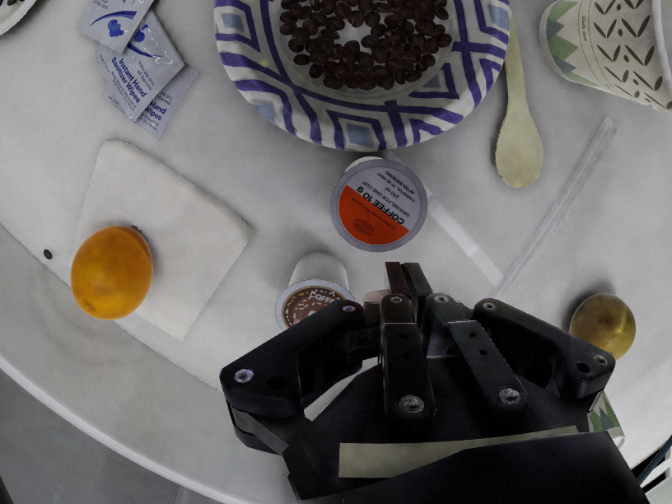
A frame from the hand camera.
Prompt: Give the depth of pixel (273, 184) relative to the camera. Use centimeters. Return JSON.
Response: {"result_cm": 21.3}

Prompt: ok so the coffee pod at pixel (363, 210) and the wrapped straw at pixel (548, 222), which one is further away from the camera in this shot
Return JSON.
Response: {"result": "wrapped straw"}

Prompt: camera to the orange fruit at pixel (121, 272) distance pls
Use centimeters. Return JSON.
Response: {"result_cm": 19.1}

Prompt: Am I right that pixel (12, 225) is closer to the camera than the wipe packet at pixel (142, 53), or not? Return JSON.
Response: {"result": false}

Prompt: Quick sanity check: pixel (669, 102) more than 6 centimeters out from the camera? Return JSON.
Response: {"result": true}

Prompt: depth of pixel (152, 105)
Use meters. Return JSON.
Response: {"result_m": 0.184}

